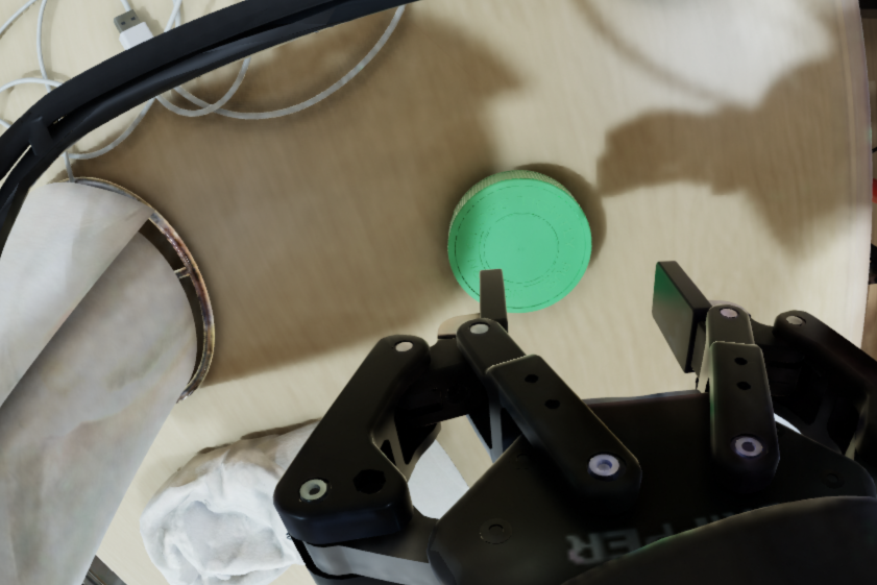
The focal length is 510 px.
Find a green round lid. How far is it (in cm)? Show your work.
Pixel: (535, 252)
Edge pixels: (448, 241), (591, 241)
Size in pixels = 591 − 448 = 143 px
Real size ≈ 6.8 cm
Depth = focal length × real size / size in pixels = 510 × 6.8 / 143 = 24.3 cm
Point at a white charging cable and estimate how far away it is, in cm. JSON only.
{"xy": [127, 34], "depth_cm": 17.2}
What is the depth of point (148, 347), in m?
0.204
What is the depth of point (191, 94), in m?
0.197
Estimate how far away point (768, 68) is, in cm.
22.4
